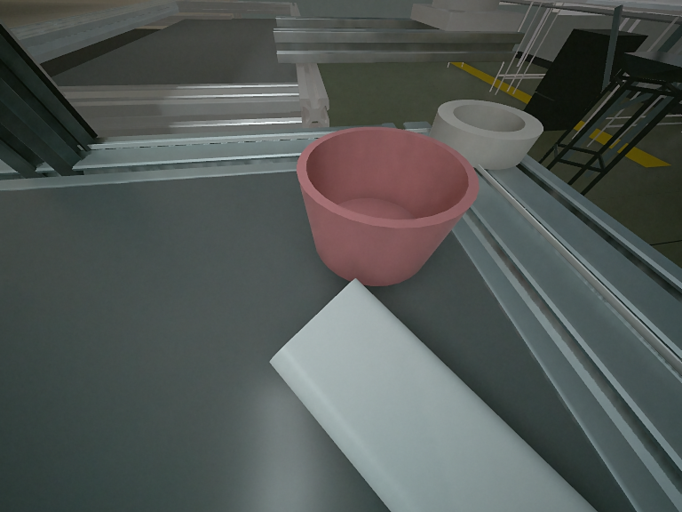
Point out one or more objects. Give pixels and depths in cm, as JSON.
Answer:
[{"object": "pink tub", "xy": [378, 189], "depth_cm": 10.4}, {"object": "white rectangular block", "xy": [356, 387], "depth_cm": 3.0}]

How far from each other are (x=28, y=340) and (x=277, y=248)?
83 mm

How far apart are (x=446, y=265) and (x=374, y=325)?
2.67 inches

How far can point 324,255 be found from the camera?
0.080m

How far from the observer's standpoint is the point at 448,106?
147 mm

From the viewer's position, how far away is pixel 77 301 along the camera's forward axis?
7.6 cm

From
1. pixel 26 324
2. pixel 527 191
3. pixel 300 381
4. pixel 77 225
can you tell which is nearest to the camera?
pixel 300 381

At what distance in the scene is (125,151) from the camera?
13.6 centimetres

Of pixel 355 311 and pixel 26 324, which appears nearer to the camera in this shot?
pixel 355 311

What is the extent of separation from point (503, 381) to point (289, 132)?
185 millimetres

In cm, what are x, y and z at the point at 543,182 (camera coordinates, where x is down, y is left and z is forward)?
(-4.7, -12.9, 13.4)

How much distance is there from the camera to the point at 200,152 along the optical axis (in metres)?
0.138

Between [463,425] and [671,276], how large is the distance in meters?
0.134

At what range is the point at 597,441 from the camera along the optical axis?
55mm

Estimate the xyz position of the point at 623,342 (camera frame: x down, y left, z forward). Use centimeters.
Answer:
(2.9, -9.5, 7.0)

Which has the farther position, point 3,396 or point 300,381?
point 3,396

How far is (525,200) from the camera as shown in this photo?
0.115m

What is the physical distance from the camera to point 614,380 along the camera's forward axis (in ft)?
0.209
